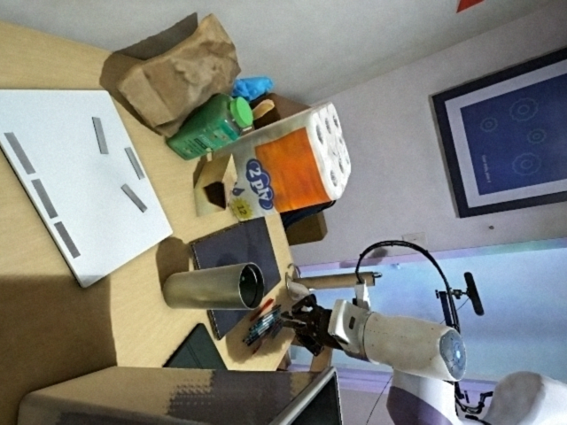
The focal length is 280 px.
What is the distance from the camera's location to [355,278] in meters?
0.93

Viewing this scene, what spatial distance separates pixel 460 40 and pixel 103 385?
5.553 ft

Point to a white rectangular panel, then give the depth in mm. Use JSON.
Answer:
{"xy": [98, 191], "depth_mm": 444}

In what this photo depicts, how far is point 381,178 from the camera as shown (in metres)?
1.60

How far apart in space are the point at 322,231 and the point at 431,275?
100.2 cm

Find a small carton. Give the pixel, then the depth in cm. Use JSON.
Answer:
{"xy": [215, 188], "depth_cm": 63.4}

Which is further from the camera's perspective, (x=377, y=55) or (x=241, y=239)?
(x=377, y=55)

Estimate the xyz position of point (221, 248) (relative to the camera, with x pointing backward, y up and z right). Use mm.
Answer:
(-687, -89, -159)

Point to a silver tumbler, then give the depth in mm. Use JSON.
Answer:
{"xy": [196, 289], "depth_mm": 489}

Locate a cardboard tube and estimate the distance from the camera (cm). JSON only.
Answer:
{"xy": [322, 283], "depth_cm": 97.3}

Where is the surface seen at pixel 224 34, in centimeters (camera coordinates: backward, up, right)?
(-52.1, 33.7, -11.4)

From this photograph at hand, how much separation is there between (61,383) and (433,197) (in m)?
1.63

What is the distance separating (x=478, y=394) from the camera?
5.642ft

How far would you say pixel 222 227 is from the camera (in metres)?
0.74

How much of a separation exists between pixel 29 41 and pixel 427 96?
153.3 cm

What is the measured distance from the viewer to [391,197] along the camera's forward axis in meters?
1.61

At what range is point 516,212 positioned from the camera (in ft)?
4.65

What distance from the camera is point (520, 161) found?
1.35 meters

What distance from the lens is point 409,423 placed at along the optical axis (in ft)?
1.52

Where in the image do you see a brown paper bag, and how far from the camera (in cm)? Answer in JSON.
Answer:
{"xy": [181, 96], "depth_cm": 55.1}

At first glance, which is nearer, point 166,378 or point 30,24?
point 166,378

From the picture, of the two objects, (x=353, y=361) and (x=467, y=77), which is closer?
(x=467, y=77)

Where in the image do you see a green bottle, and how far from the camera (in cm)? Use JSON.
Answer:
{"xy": [216, 123], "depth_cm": 54.9}
